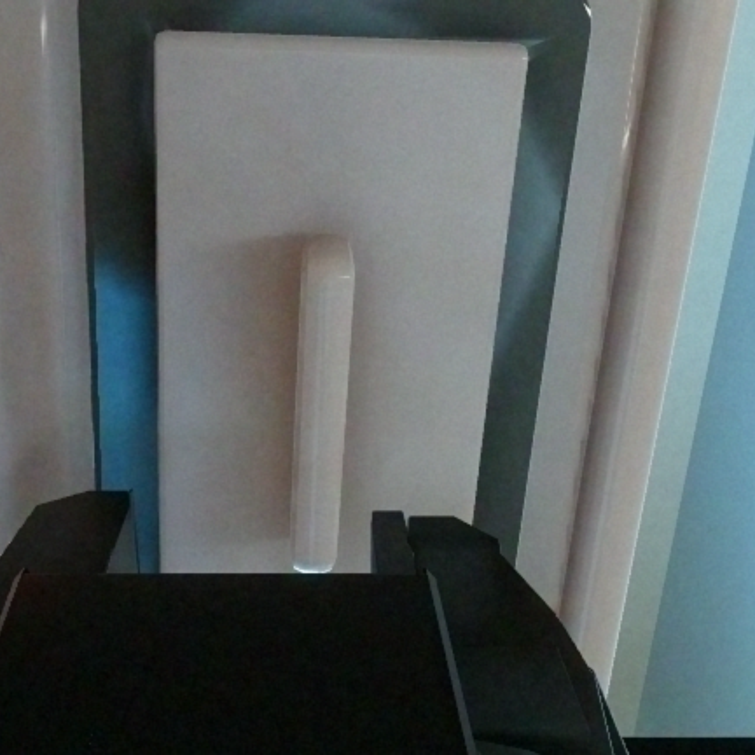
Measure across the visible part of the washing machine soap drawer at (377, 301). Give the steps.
Real span: about 5.0 cm
Endpoints: (157, 301), (499, 301)
Span in pixels = 499 - 157 = 342 px
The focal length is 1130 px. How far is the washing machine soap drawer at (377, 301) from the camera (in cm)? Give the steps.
Distance from the camera = focal length * real span / span in pixels = 1130 * 5.0 / 342 = 16.5 cm
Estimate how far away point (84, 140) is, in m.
0.160
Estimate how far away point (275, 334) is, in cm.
16.6
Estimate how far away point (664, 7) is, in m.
0.153
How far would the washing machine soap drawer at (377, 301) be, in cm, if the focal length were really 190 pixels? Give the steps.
Distance from the camera = focal length * real span / span in pixels = 190 * 5.0 / 342 = 2.8 cm
